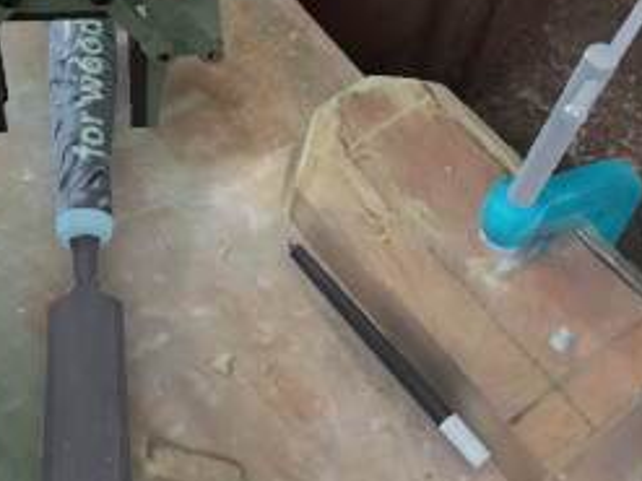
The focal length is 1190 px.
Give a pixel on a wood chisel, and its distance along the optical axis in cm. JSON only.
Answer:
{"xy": [87, 318], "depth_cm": 51.8}

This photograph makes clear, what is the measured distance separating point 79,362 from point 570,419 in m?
0.21

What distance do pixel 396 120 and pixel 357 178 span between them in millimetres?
37

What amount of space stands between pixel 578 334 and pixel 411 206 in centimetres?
9.0

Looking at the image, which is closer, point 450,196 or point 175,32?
point 175,32

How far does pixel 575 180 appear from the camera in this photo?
20.39 inches

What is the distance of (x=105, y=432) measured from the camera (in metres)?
0.50

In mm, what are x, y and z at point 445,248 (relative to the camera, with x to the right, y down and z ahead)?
(55, 3, 531)

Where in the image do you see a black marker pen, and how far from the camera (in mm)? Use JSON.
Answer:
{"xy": [417, 380], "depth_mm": 527}

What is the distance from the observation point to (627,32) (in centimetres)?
43.8

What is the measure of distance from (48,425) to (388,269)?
0.16 m

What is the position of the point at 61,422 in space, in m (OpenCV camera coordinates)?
(-0.109, 0.077, 0.498)

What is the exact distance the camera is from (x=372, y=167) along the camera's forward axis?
548 millimetres

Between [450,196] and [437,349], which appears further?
[450,196]

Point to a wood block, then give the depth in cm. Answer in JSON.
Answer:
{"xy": [414, 149], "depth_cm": 55.6}

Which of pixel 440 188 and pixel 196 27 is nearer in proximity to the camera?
pixel 196 27

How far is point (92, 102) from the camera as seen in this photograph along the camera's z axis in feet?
1.81

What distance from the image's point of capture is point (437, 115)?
0.57m

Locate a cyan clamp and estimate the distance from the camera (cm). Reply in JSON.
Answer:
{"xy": [622, 191], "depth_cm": 54.5}

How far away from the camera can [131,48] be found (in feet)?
1.64

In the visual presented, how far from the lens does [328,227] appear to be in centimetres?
53.9
